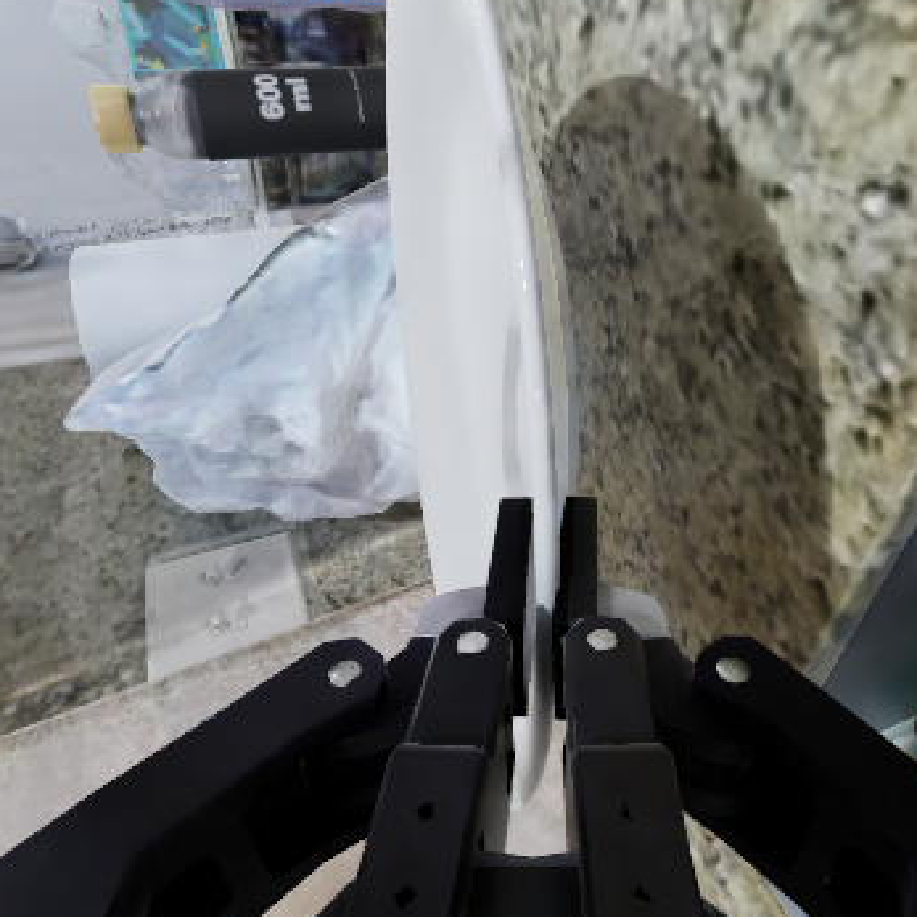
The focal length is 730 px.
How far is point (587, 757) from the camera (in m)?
0.087
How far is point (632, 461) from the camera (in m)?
0.360
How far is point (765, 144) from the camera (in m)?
0.233
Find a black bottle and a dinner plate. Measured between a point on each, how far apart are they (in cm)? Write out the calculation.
Black bottle: pixel (223, 130), depth ≈ 56.3 cm
Dinner plate: pixel (511, 421), depth ≈ 22.1 cm
Offset across the image ≈ 32.2 cm
Depth offset = 56.3 - 22.1 = 34.2 cm
Distance = √(offset across the image² + depth offset²) = √(32.2² + 34.2²) = 47.0 cm
